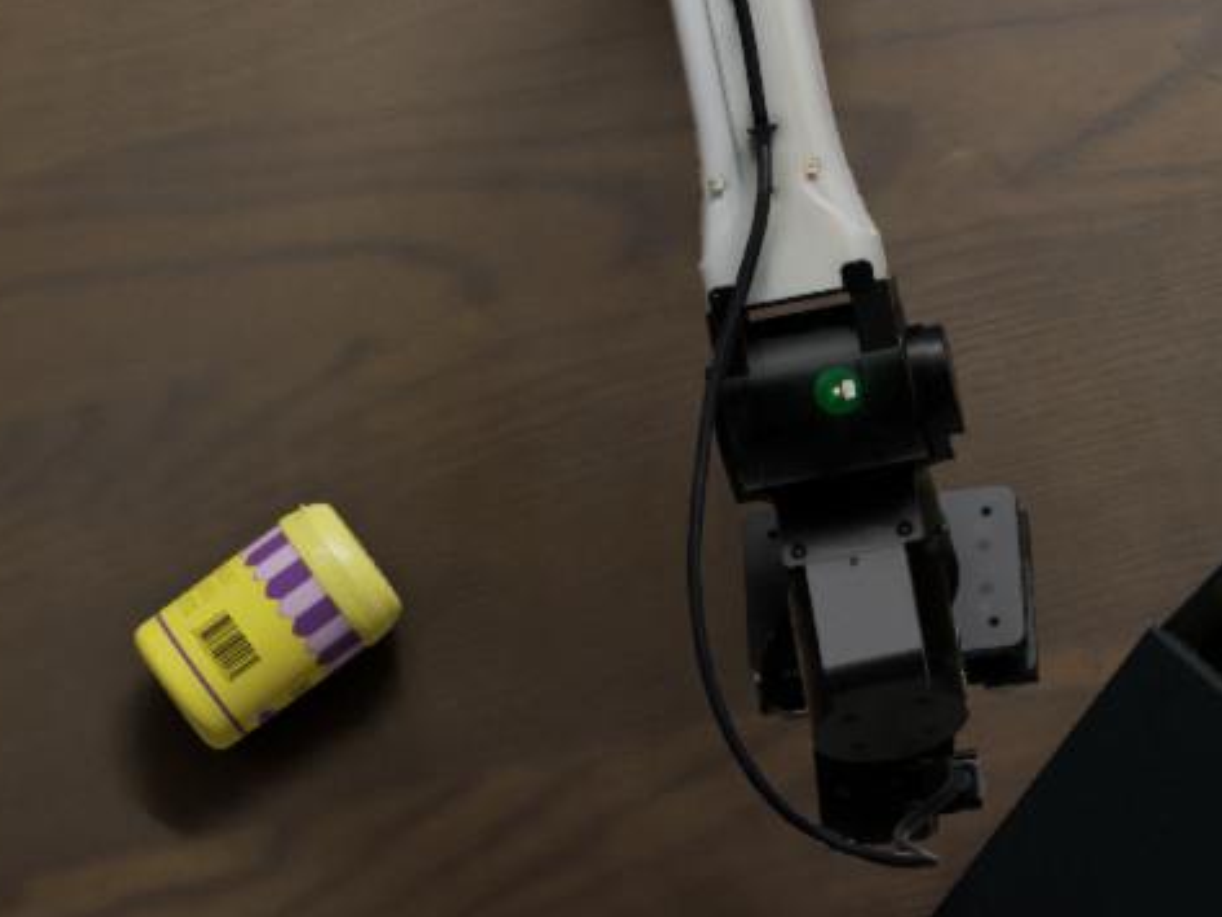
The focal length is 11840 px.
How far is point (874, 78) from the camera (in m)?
4.597
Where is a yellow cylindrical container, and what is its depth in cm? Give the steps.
Location: (226, 670)
Endpoints: (170, 699), (366, 553)
Apparent size = √((366 − 170)² + (699 − 553)²) = 244 px
Physical size ≈ 9.3 cm
Distance = focal length × physical size ÷ apparent size = 11840 × 9.3 ÷ 244 = 451.3 cm
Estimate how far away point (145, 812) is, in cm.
458.3
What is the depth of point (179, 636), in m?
4.535
